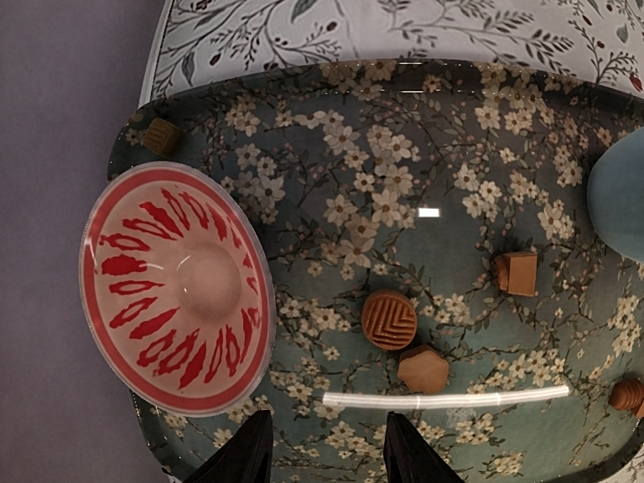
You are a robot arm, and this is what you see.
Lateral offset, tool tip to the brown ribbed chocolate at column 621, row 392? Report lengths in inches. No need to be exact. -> Around 8 in to the right.
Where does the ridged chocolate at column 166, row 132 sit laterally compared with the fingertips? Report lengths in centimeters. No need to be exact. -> It comes to 10 cm to the left.
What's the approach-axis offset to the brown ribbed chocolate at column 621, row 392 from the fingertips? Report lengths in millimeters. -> About 19 mm along the axis.
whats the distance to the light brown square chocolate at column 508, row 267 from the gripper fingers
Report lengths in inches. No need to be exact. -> approx 4 in
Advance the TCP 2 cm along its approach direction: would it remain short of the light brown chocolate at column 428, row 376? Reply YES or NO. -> YES
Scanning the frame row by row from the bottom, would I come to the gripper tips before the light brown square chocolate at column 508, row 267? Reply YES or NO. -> YES.
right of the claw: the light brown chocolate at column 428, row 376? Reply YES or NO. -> YES
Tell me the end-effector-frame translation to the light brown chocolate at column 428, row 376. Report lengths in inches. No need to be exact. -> It's 2 in to the right, 1 in down and 2 in forward.
